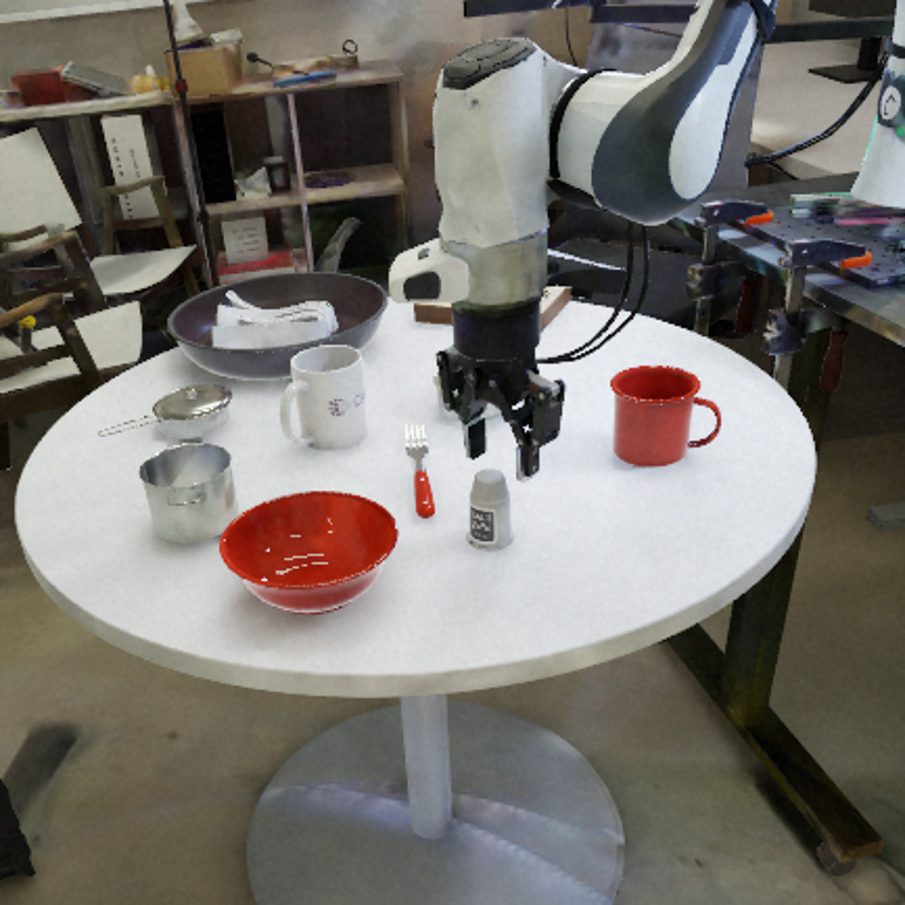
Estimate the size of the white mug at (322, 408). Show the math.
True span ≈ 12.5 cm
Edges: (317, 347), (326, 450)
Span in the image = √((326 - 317)² + (450 - 347)²) = 103 px
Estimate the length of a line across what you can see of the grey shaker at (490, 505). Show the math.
True span ≈ 8.0 cm
Edges: (490, 468), (490, 551)
Span in the image = 551 - 468 = 83 px
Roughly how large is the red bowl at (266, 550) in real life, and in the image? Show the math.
True span ≈ 15.3 cm
Edges: (219, 552), (390, 552)
Span in the image = 390 - 219 = 171 px
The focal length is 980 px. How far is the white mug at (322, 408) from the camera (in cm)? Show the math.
Distance from the camera = focal length · true span / span in the image = 980 · 12.5 / 103 = 118.9 cm
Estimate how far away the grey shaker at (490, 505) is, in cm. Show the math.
Distance from the camera = focal length · true span / span in the image = 980 · 8.0 / 83 = 94.5 cm
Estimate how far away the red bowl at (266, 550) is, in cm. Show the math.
Distance from the camera = focal length · true span / span in the image = 980 · 15.3 / 171 = 87.7 cm
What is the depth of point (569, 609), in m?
0.858
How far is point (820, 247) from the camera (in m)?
1.119
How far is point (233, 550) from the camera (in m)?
0.901
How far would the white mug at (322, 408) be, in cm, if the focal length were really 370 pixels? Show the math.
Distance from the camera = focal length · true span / span in the image = 370 · 12.5 / 103 = 44.9 cm
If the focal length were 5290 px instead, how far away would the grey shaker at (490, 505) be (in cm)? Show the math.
Distance from the camera = focal length · true span / span in the image = 5290 · 8.0 / 83 = 509.9 cm
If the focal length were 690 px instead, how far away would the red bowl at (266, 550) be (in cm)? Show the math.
Distance from the camera = focal length · true span / span in the image = 690 · 15.3 / 171 = 61.7 cm
